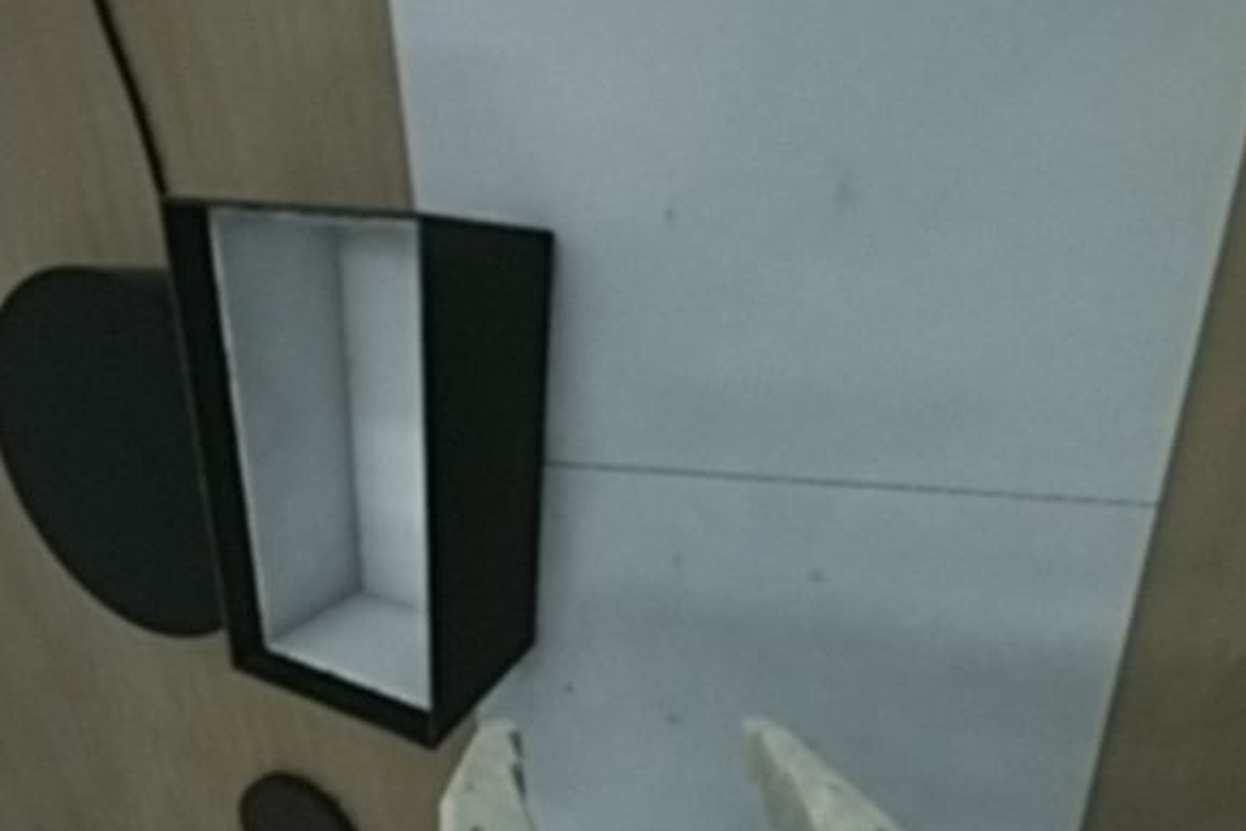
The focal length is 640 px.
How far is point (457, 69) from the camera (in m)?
0.189
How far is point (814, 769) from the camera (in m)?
0.105
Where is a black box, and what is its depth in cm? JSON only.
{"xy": [431, 392], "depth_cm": 15.2}
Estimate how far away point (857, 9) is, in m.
0.151
